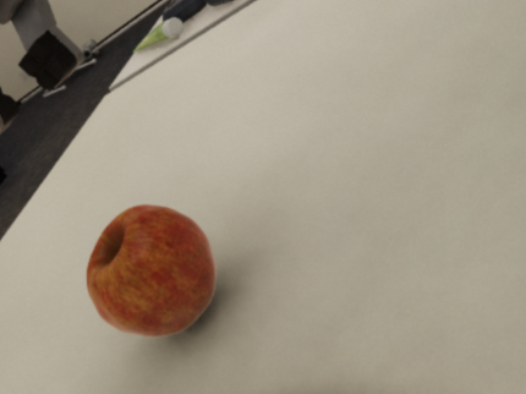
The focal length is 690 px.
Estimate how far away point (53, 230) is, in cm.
73.2
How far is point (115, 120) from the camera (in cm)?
90.2
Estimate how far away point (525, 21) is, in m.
0.41
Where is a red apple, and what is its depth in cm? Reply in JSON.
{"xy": [142, 245], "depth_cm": 37.8}
